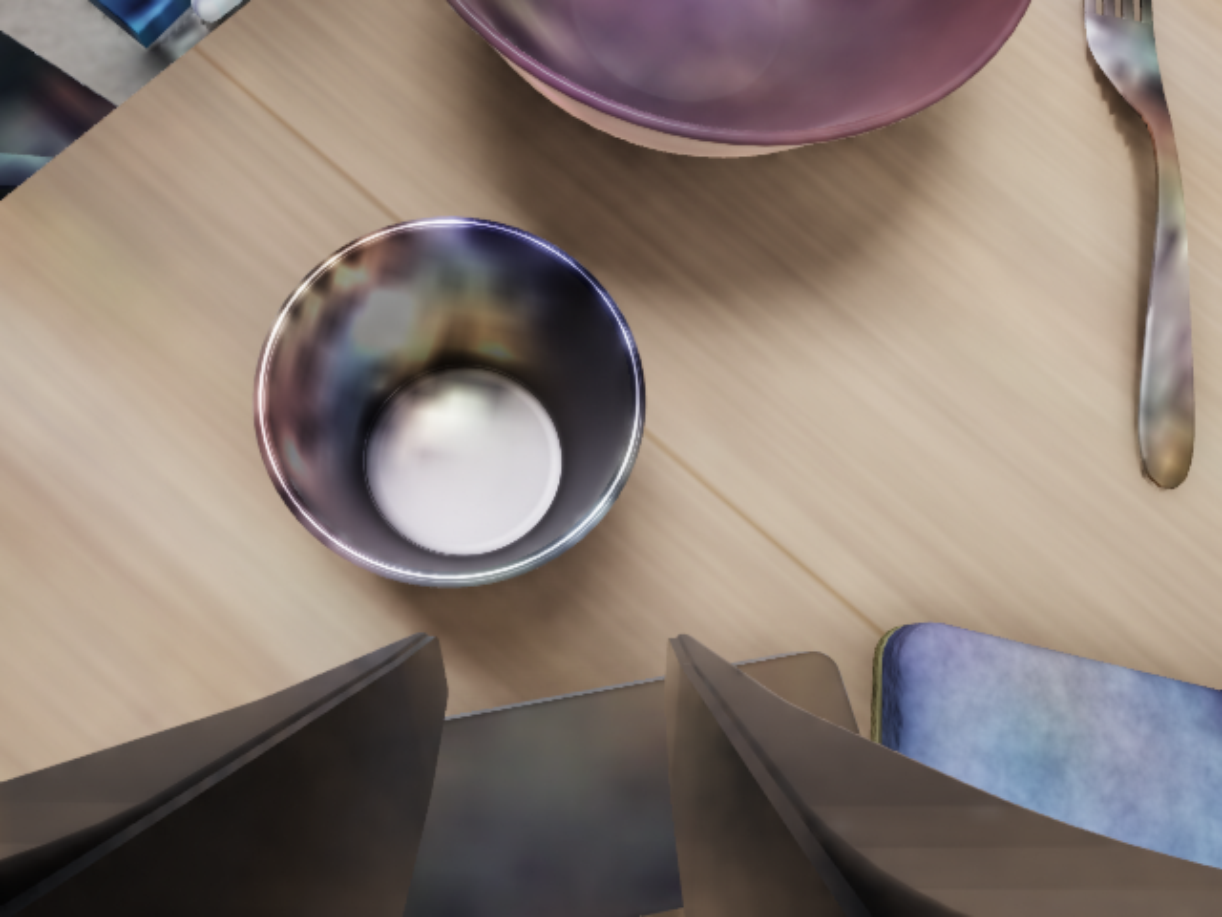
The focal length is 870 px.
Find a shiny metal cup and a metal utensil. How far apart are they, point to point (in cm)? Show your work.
Shiny metal cup: pixel (398, 423), depth ~ 21.7 cm
Metal utensil: pixel (1137, 67), depth ~ 27.0 cm
Difference in the image plane ~ 24.3 cm
Depth difference = 27.0 - 21.7 = 5.3 cm
Distance = sqrt(difference in the image plane**2 + depth difference**2) = sqrt(24.3**2 + 5.3**2) = 24.9 cm
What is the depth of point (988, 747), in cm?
20.1
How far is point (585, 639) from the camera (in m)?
0.213
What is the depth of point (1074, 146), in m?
0.266
